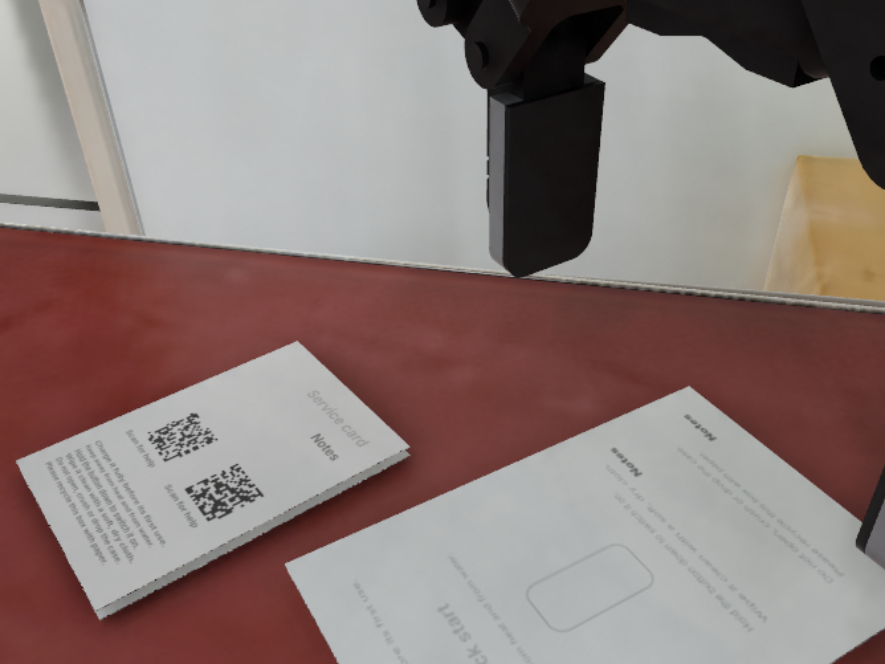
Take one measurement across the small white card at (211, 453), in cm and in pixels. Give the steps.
Real span: about 7.0 cm
Edges: (55, 536), (344, 384)
Span in the image = sqrt((344 - 55)^2 + (536 - 384)^2) = 327 px
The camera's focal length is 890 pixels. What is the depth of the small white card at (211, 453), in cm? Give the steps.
Depth = focal length * real span / span in the image = 890 * 7.0 / 327 = 19.1 cm
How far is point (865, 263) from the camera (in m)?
1.059
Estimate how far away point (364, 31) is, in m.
1.361
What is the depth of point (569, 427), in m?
0.209
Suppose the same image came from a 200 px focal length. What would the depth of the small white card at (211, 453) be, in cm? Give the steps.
Depth = focal length * real span / span in the image = 200 * 7.0 / 327 = 4.3 cm
